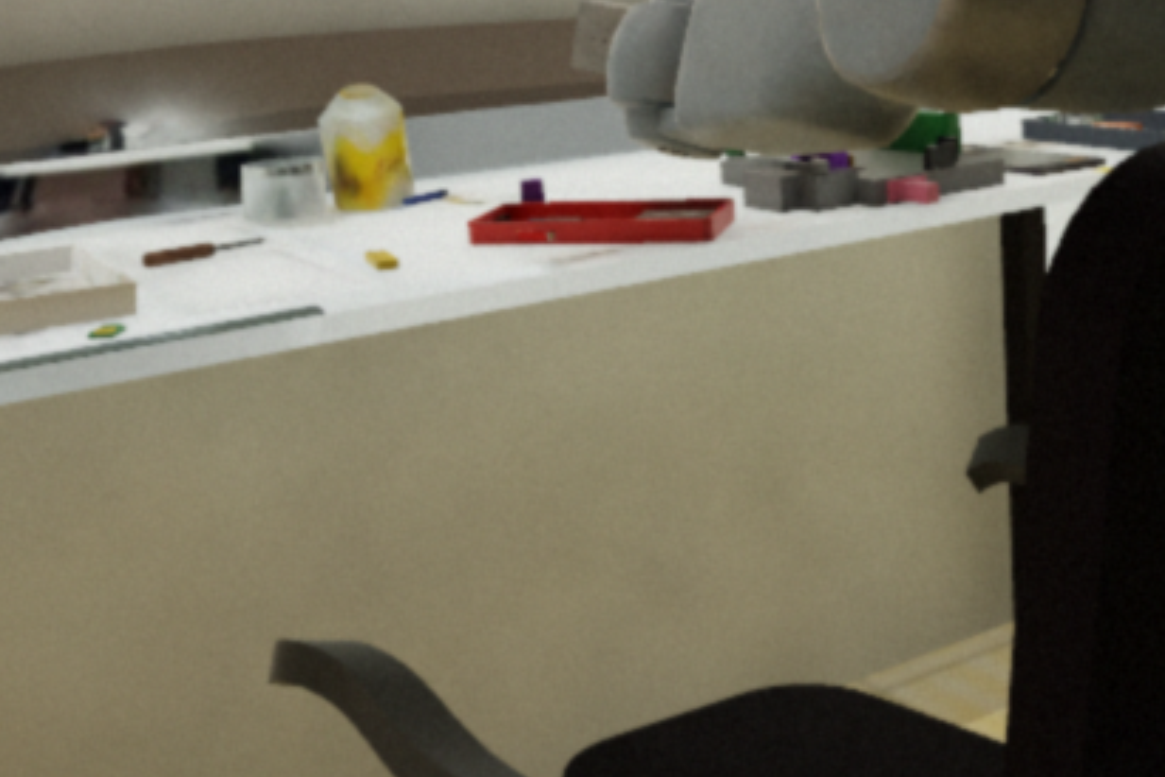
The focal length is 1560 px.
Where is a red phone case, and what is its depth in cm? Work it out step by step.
Position in the image: (593, 214)
Endpoints: (468, 224), (733, 220)
Apparent size = √((733 - 468)² + (224 - 220)²) = 265 px
True size ≈ 18.2 cm
Depth = focal length × true size / apparent size = 1560 × 18.2 / 265 = 107.1 cm
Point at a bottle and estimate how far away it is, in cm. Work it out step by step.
Position in the image: (367, 177)
Endpoints: (357, 99), (375, 209)
Apparent size = √((375 - 357)² + (209 - 99)²) = 111 px
True size ≈ 9.2 cm
Depth = focal length × true size / apparent size = 1560 × 9.2 / 111 = 129.3 cm
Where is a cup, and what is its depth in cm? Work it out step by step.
Position in the image: (296, 197)
Endpoints: (241, 188), (325, 188)
Apparent size = 325 - 241 = 84 px
True size ≈ 6.6 cm
Depth = focal length × true size / apparent size = 1560 × 6.6 / 84 = 122.6 cm
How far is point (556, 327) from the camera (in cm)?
166.2
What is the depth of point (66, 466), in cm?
140.6
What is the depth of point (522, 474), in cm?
165.4
